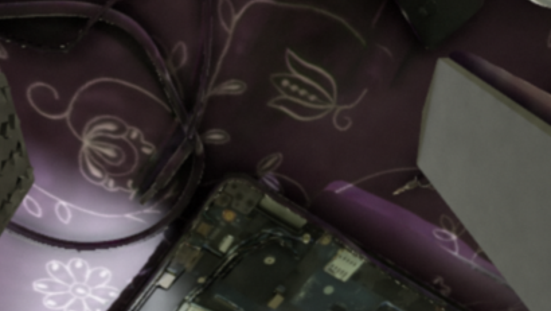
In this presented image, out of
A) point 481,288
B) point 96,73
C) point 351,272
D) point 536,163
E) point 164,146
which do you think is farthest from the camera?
point 481,288

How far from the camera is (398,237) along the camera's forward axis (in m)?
0.278

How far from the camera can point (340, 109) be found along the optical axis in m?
0.237

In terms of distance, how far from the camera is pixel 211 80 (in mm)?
219

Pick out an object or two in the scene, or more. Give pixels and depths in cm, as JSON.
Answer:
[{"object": "thin cable", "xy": [159, 185], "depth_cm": 22.7}]

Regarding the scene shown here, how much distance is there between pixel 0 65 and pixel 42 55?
0.067 feet

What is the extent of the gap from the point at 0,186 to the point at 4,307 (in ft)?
0.747

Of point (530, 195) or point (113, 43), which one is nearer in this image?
point (530, 195)

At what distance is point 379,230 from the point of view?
0.274 m

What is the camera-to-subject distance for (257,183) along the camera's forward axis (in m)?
0.232

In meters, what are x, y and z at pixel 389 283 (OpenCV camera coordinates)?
(0.066, 0.075, 0.272)

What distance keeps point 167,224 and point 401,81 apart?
0.476 ft

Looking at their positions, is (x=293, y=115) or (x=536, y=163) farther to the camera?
(x=293, y=115)

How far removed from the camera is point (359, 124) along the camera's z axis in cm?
24.3

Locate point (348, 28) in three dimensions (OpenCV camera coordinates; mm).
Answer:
(35, -61, 221)

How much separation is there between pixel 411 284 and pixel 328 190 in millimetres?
79

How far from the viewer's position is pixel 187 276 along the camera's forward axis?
245 mm

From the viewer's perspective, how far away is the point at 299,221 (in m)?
0.244
